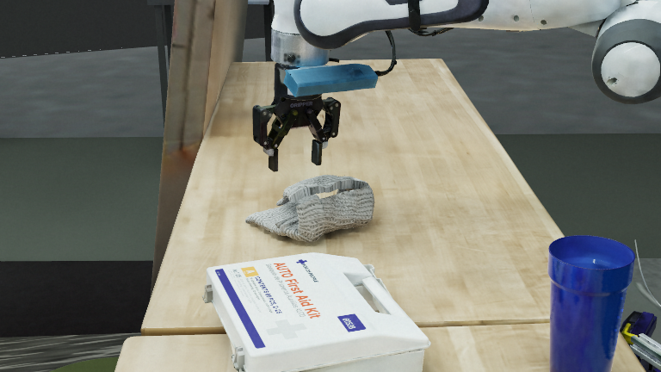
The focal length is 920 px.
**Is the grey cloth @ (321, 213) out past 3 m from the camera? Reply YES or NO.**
NO

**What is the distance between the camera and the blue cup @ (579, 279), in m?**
About 0.93 m

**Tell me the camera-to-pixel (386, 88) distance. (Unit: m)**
About 2.25 m

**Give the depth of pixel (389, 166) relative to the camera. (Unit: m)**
About 1.69 m

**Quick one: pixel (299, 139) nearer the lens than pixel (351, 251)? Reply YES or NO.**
NO

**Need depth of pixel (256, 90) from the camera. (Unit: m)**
About 2.24 m

